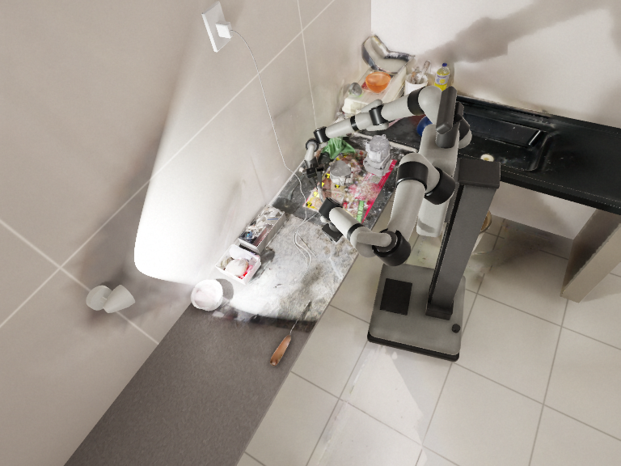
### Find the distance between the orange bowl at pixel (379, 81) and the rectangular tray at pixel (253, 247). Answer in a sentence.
The distance separating the orange bowl at pixel (379, 81) and the rectangular tray at pixel (253, 247) is roughly 108 cm.

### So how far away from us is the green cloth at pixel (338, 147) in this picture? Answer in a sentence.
From the lens, the green cloth at pixel (338, 147) is about 193 cm away.

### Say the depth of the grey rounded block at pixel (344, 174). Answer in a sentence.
The camera depth at the grey rounded block at pixel (344, 174) is 175 cm.

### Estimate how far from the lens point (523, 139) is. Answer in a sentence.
The distance from the camera to point (523, 139) is 196 cm.

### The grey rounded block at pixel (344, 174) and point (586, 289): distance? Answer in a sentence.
The estimated distance from point (586, 289) to the grey rounded block at pixel (344, 174) is 149 cm.

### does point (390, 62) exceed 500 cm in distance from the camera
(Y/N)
N

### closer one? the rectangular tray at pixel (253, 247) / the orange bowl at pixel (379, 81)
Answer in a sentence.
Weighing the rectangular tray at pixel (253, 247) against the orange bowl at pixel (379, 81) for camera distance, the nearer is the rectangular tray.

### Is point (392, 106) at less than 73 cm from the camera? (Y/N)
N

